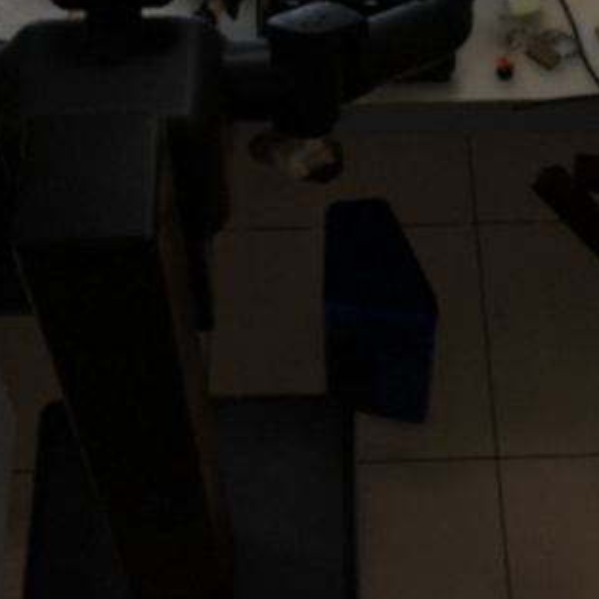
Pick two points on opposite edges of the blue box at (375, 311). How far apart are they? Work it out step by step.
True size ≈ 20.2 cm
Edge pixels: (323, 311), (438, 311)
Size in the image = 438 − 323 = 115 px
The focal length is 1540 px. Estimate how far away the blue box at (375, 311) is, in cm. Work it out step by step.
Distance = focal length × true size ÷ size in the image = 1540 × 20.2 ÷ 115 = 270.5 cm
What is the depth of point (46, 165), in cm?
160.6
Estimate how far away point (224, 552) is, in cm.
241.3
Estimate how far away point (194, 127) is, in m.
1.731
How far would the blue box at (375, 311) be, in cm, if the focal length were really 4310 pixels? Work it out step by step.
Distance = focal length × true size ÷ size in the image = 4310 × 20.2 ÷ 115 = 757.1 cm
